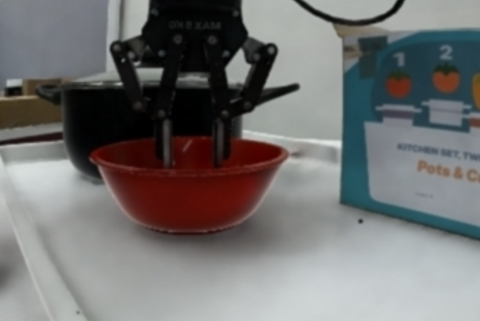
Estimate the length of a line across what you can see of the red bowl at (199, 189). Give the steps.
Physical size ≈ 12.1 cm
Edge pixels: (107, 185), (271, 185)
Size in the image = 271 − 107 = 164 px
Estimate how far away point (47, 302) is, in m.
0.14
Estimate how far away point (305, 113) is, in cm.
106.9
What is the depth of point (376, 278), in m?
0.22
